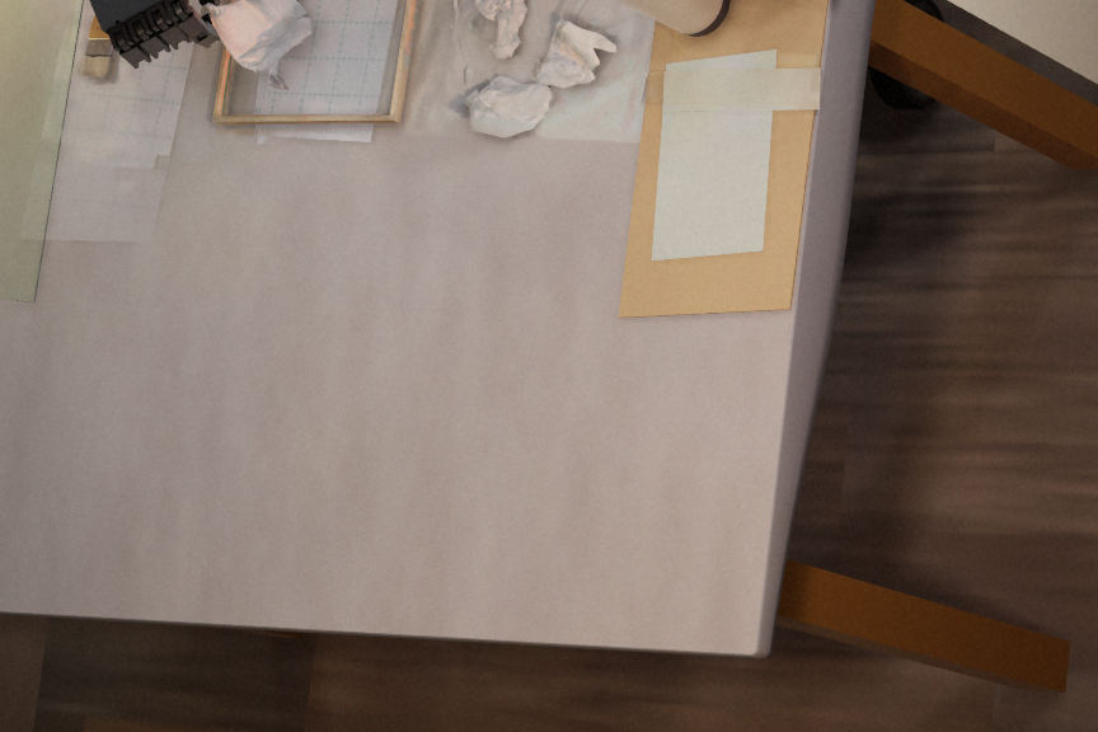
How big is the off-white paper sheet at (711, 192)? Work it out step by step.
Real size ≈ 18.2 cm
Opposite edges: (707, 256), (717, 110)
Size in pixels = sqrt((717 - 707)^2 + (256 - 110)^2) = 146 px
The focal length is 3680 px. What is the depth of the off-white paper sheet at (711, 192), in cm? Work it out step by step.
Depth = focal length * real size / size in pixels = 3680 * 18.2 / 146 = 458.7 cm
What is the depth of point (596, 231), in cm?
457.3
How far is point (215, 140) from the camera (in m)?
4.985
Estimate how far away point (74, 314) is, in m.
5.079
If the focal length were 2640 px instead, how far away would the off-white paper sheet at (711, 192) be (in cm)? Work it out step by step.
Depth = focal length * real size / size in pixels = 2640 * 18.2 / 146 = 329.1 cm
